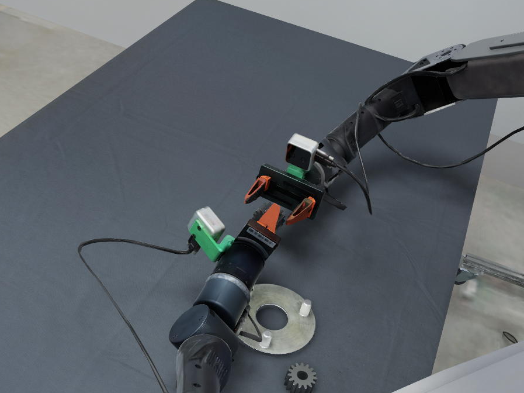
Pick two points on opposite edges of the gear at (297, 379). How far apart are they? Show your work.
Actual span: about 4.2 cm
Edges: (286, 375), (314, 385)
Span in the image = sqrt((314 - 286)^2 + (385 - 375)^2) = 30 px
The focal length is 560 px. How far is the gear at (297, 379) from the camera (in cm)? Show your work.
Depth = focal length * actual span / span in the image = 560 * 4.2 / 30 = 78.4 cm
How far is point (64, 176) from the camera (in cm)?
104.8
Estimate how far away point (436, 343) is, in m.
0.887
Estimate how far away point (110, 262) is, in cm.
91.7
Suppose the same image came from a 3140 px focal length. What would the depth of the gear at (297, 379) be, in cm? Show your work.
Depth = focal length * actual span / span in the image = 3140 * 4.2 / 30 = 439.6 cm
